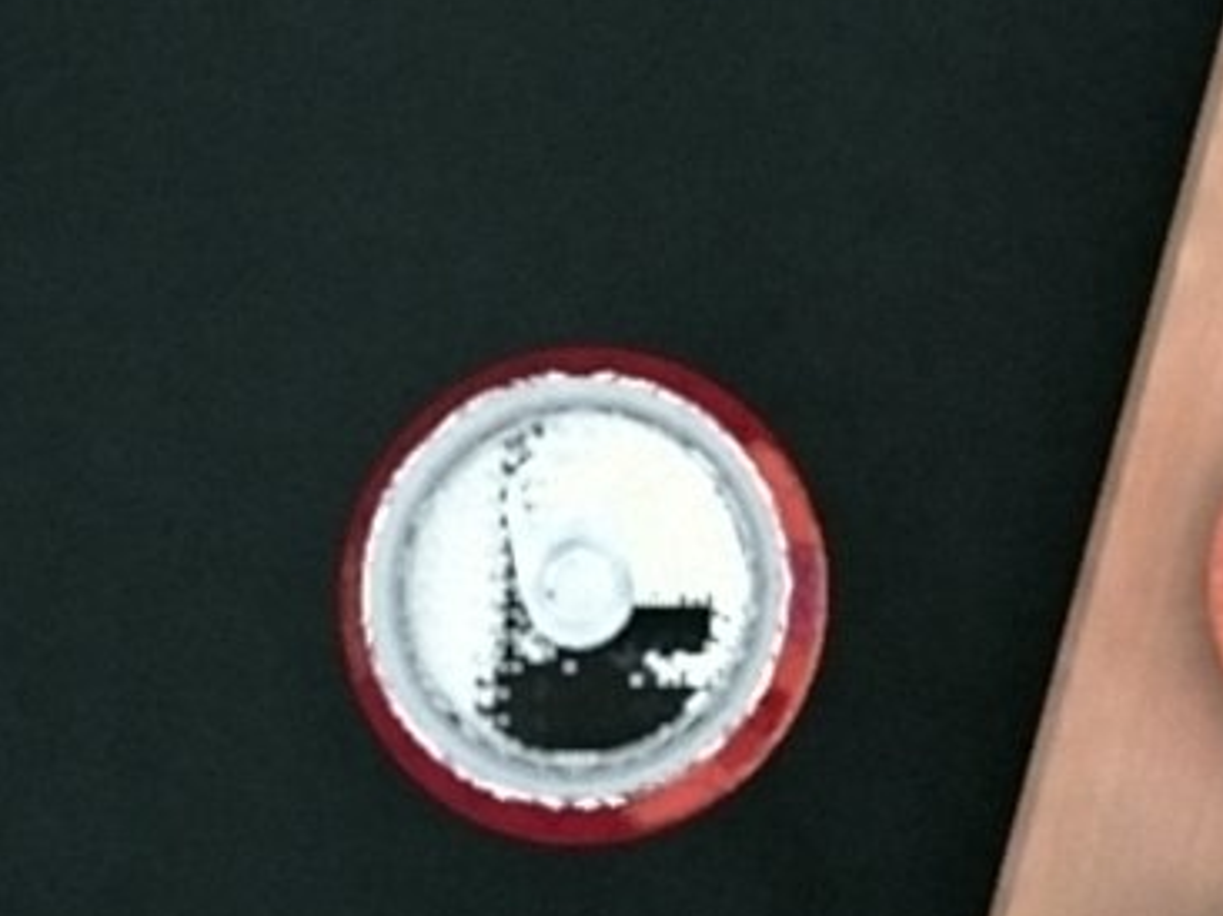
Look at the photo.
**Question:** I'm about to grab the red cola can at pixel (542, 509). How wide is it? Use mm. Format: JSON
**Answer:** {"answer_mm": 64}

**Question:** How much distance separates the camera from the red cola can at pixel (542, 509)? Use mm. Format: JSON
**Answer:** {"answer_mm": 201}

